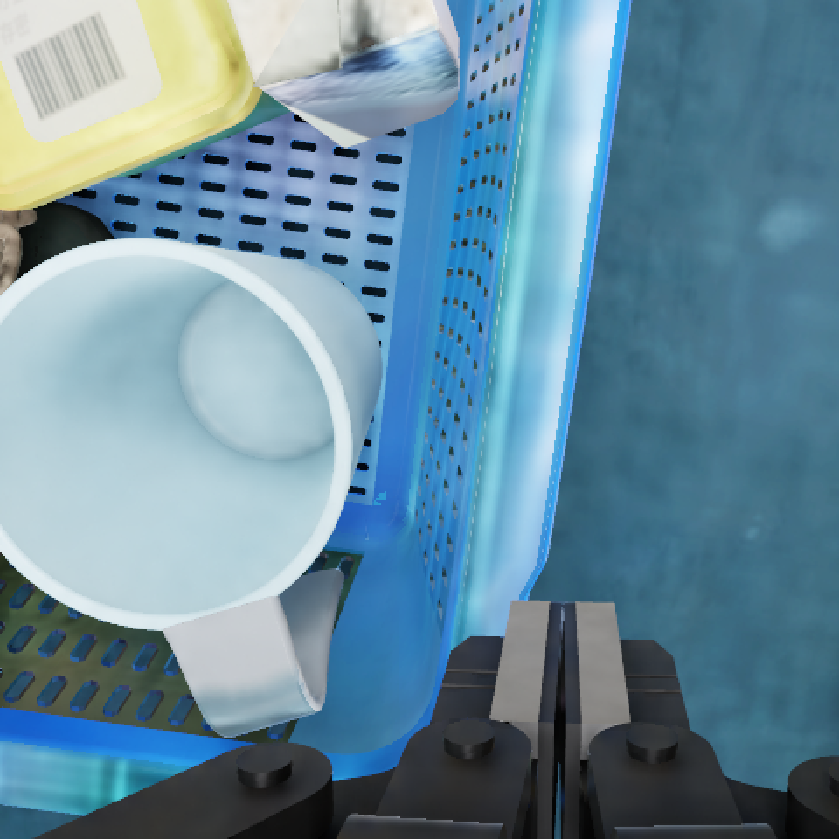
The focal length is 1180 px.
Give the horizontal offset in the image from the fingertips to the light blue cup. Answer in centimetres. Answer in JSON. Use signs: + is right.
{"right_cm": -10.4}
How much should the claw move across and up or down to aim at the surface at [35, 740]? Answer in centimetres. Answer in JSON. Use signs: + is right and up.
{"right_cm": -11.6, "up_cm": -5.8}
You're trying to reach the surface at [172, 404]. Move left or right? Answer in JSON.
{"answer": "left"}
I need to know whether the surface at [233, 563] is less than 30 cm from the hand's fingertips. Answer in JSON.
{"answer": true}
